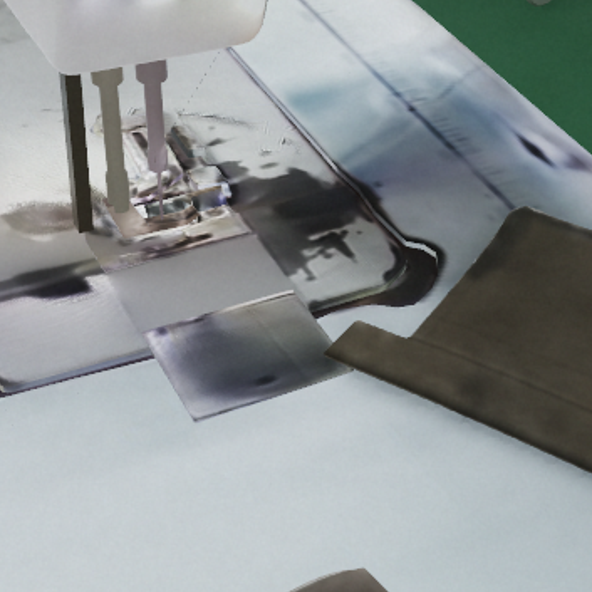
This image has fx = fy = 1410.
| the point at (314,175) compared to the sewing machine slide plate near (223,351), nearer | The sewing machine slide plate near (223,351) |
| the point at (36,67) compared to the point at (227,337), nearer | The point at (227,337) |
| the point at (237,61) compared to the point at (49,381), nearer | The point at (49,381) |
